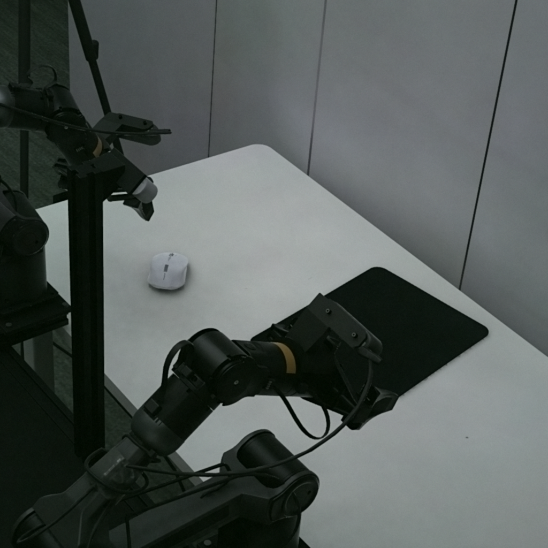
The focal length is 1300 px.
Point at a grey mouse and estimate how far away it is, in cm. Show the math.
Location: (167, 276)
Edges: (150, 267), (186, 273)
Span in pixels = √((186 - 150)² + (273 - 267)²) = 36 px
Physical span ≈ 5.9 cm
Depth = focal length · physical span / span in pixels = 1300 · 5.9 / 36 = 213.1 cm
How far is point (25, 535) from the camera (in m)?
1.298
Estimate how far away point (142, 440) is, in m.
1.307
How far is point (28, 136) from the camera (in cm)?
243.2
